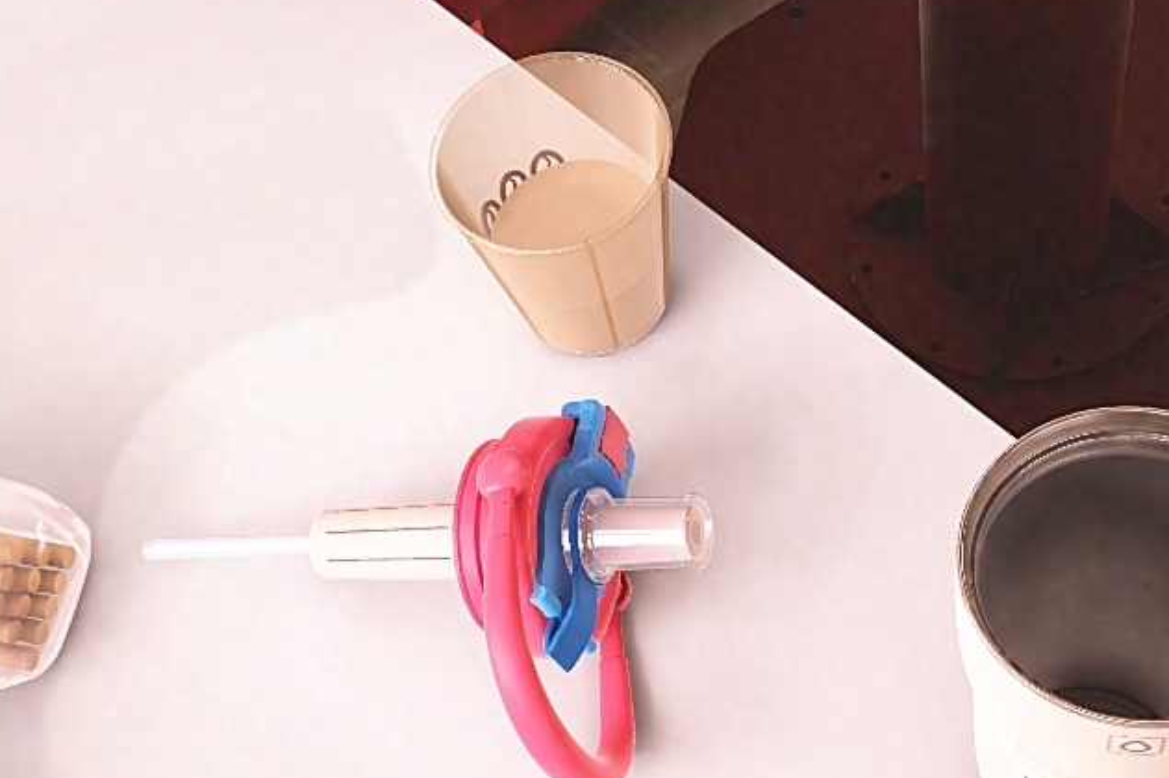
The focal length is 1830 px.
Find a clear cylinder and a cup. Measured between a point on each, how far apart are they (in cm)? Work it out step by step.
Clear cylinder: at (686, 532), depth ≈ 62.7 cm
Cup: at (580, 238), depth ≈ 72.6 cm
Difference in the image plane ≈ 11.1 cm
Depth difference = 72.6 - 62.7 = 9.9 cm
Distance = √(difference in the image plane² + depth difference²) = √(11.1² + 9.9²) = 14.9 cm
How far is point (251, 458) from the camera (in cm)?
76.8
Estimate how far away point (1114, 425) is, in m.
0.478
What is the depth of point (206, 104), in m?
0.869
